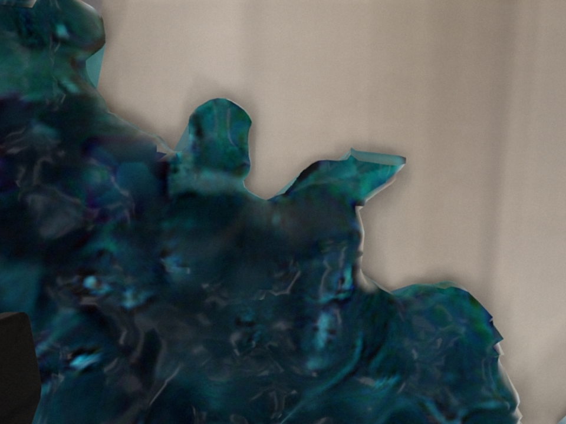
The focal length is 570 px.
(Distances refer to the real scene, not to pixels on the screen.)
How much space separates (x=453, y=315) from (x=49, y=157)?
0.12 meters

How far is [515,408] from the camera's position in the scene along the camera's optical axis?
0.17 m

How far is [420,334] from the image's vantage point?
176mm

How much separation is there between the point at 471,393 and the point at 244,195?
0.09m

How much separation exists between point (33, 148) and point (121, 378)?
0.215ft

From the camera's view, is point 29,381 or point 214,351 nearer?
point 29,381

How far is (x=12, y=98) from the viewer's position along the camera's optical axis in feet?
0.51

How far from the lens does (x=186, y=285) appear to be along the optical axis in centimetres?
14.7

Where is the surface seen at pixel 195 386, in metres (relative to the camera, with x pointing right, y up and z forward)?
(-0.024, -0.048, 0.159)

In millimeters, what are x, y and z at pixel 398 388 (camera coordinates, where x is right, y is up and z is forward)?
(35, -54, 174)

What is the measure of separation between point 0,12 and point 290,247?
0.324 ft

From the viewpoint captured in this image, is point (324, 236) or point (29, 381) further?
point (324, 236)

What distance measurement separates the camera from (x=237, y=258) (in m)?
0.16

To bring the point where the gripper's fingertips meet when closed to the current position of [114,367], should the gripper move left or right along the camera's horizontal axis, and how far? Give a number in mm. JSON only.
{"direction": "left", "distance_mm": 49}

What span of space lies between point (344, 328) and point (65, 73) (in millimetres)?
105

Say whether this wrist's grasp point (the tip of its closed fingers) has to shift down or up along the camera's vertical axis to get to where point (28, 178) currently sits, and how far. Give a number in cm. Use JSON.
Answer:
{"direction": "up", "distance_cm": 2.8}

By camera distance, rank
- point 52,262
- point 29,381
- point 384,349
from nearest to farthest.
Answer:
point 29,381
point 52,262
point 384,349

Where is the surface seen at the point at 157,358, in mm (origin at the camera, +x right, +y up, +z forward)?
(-34, -39, 153)

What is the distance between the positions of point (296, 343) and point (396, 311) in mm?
39

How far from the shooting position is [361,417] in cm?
17.3

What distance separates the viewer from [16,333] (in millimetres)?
77

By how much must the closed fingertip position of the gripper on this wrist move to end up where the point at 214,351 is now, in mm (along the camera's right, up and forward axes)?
(-22, -19, 72)

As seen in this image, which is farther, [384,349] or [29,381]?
[384,349]

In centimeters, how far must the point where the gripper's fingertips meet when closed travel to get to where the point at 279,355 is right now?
7.6

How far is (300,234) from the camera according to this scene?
157 mm

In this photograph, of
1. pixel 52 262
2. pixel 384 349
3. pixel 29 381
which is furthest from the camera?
pixel 384 349

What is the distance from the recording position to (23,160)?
153 millimetres
